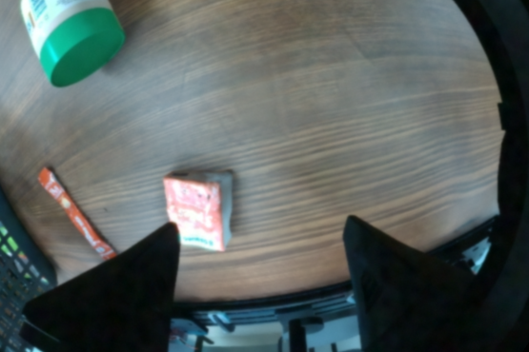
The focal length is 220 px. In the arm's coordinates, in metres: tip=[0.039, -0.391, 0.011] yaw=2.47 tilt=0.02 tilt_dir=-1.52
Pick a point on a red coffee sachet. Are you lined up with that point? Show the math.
Red coffee sachet: at (49, 185)
Spot straight below the gripper: (262, 157)
Error right in the picture ~ -0.269 m
Error up in the picture ~ -0.021 m
Picture right, in the arm's axes = (cos(yaw), sin(yaw)) = (cos(2.47), sin(2.47)) = (-0.783, 0.622)
Picture up, in the arm's axes = (-sin(yaw), cos(yaw)) = (-0.622, -0.783)
Move = error right * picture right + error up * picture up = -0.269 * (-0.783, 0.622) + (-0.021) * (-0.622, -0.783) = (0.224, -0.151) m
Goal = tip + move = (0.039, -0.391) + (0.224, -0.151) = (0.263, -0.542) m
Distance to move = sqrt(0.224**2 + (-0.151)**2) = 0.270 m
Lined up (within 0.02 m)? 0.270 >= 0.02, so no
